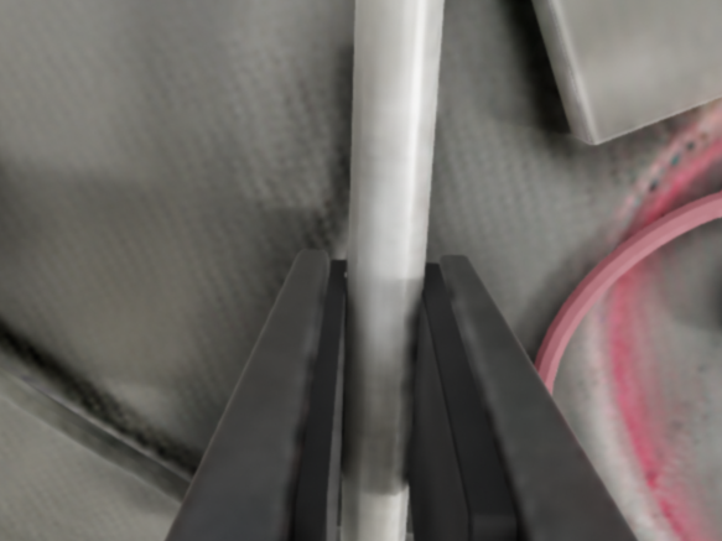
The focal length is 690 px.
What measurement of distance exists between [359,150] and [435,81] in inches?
0.42

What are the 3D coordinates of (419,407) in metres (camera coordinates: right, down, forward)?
(0.007, 0.016, 0.080)

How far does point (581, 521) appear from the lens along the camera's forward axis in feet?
0.141

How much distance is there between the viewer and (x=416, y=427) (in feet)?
0.271

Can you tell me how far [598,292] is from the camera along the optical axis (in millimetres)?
100

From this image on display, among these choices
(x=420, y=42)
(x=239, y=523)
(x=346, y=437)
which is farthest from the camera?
(x=346, y=437)

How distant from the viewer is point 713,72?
3.31 inches

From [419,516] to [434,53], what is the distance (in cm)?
5.0

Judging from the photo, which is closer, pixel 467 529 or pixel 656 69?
pixel 467 529

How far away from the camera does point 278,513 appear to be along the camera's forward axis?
4.3cm

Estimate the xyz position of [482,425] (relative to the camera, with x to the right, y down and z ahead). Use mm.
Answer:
(10, 12, 55)

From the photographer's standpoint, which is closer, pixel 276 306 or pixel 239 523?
pixel 239 523

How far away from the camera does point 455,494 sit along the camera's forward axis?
0.166 ft

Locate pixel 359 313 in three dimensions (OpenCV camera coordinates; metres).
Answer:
(0.000, 0.005, 0.081)

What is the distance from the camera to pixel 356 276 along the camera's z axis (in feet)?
0.262

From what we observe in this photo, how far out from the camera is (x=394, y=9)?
6.7cm

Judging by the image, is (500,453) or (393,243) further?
(393,243)

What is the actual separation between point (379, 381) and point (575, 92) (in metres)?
0.043

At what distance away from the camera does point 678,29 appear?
8.2 cm

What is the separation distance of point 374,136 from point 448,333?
2.2 cm

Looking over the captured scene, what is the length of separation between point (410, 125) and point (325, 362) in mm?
26

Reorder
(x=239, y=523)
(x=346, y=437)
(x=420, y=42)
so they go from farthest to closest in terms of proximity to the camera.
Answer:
1. (x=346, y=437)
2. (x=420, y=42)
3. (x=239, y=523)
